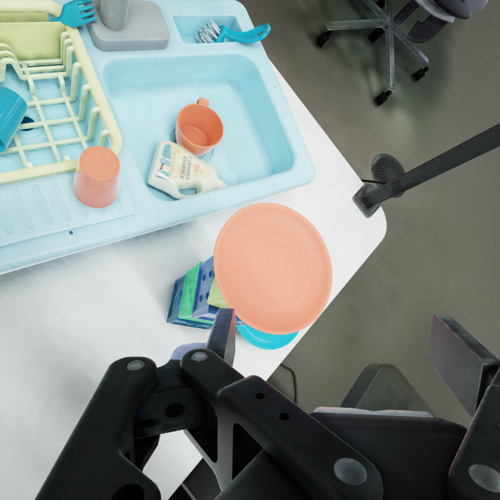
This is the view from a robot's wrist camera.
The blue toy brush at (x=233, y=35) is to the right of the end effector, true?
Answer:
no
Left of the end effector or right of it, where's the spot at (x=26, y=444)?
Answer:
left
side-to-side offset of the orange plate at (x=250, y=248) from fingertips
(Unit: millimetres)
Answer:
left 40 mm
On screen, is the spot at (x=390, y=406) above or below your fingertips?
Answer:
below
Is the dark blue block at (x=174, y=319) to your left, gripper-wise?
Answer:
yes
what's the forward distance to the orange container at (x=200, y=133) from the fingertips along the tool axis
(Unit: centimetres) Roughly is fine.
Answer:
about 34 cm
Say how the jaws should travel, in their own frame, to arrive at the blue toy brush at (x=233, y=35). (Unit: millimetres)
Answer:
left 74 mm, then up 217 mm, then forward 366 mm
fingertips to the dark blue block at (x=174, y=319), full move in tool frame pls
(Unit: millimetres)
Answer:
left 130 mm, then down 107 mm, then forward 213 mm
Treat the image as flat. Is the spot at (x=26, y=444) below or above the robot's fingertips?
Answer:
below
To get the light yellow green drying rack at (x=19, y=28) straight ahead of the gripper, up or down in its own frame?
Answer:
up
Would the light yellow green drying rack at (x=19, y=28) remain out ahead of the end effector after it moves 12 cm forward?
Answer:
yes
